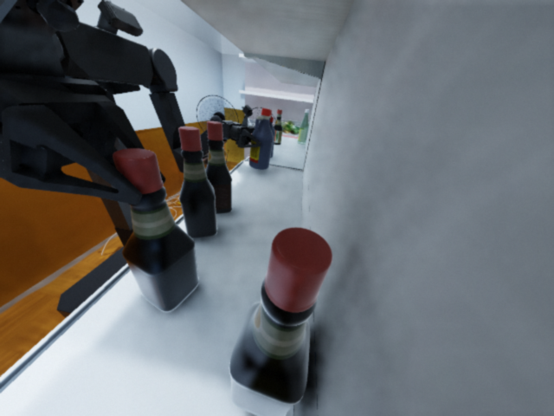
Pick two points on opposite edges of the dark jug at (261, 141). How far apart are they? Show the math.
True span ≈ 19.6 cm
Opposite edges: (258, 169), (265, 116)
Apparent span = √((265 − 258)² + (169 − 116)²) = 53 px
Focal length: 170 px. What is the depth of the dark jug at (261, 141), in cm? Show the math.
Depth = focal length × true span ÷ apparent span = 170 × 19.6 ÷ 53 = 62.9 cm
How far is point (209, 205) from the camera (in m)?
0.323
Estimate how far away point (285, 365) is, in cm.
11.4
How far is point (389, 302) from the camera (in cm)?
6.2
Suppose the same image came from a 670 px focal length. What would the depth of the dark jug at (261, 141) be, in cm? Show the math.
Depth = focal length × true span ÷ apparent span = 670 × 19.6 ÷ 53 = 247.8 cm
